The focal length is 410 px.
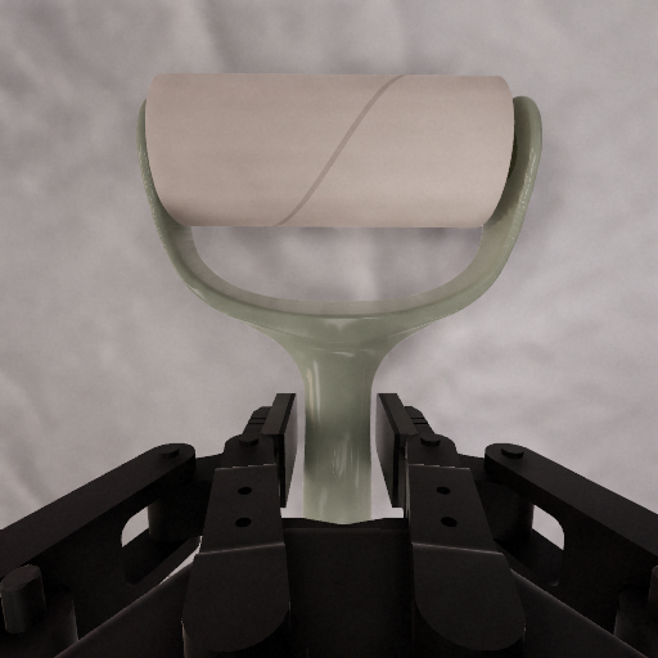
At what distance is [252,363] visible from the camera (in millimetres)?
174

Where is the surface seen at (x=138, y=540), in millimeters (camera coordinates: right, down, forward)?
(-45, 50, 97)

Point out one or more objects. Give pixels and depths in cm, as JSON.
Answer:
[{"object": "lint roller", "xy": [336, 464], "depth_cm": 12.6}, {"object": "paper roll", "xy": [297, 125], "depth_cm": 11.1}]

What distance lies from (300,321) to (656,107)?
0.518ft

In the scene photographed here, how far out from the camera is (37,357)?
0.569ft

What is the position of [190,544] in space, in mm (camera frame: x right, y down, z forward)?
(-33, 51, 99)

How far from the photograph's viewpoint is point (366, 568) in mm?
64

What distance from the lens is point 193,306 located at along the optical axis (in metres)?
0.169

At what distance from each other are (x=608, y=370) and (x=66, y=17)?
9.89 inches

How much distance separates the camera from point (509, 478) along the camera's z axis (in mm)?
92

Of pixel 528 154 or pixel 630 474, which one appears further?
pixel 630 474

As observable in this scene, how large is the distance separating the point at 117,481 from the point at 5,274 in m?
0.131

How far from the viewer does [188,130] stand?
0.364 feet

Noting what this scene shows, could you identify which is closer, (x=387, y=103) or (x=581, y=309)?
(x=387, y=103)

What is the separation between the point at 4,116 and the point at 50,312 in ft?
0.247

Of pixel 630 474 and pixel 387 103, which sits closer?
pixel 387 103

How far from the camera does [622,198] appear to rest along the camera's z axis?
0.526 feet

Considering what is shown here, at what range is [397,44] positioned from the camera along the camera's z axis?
0.488 ft
